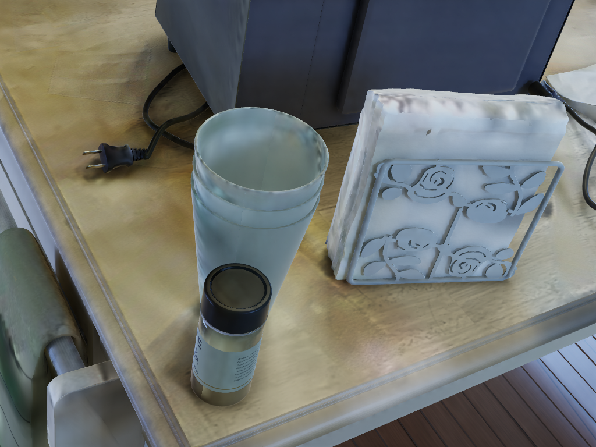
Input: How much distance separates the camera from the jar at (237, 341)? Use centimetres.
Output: 53.7
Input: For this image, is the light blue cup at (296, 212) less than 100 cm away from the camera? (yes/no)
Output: yes
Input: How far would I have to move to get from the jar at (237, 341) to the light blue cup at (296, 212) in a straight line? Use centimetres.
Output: 9.2
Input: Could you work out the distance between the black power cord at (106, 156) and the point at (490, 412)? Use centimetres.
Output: 125.9
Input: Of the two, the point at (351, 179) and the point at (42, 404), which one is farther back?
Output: point at (42, 404)
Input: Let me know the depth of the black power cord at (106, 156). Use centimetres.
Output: 73.2
